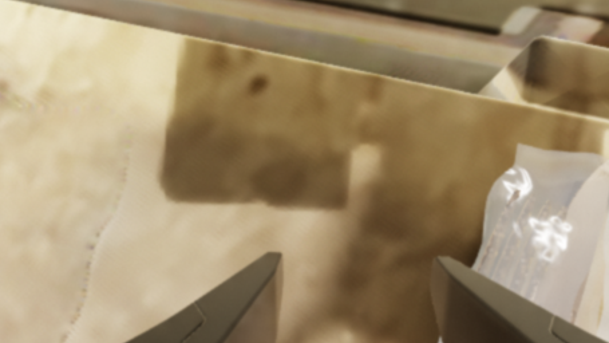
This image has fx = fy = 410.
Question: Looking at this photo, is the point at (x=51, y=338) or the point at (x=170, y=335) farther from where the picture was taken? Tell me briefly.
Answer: Probably the point at (x=51, y=338).

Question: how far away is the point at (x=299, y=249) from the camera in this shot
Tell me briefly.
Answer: Around 5.7 inches.

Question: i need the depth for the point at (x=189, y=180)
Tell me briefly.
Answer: The point at (x=189, y=180) sits about 5.9 inches away.

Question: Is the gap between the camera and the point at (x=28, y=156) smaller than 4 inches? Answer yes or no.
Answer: no

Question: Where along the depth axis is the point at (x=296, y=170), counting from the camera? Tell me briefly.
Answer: It's roughly 5.8 inches from the lens.

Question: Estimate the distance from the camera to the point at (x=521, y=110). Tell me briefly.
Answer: Depth: 5.8 inches.

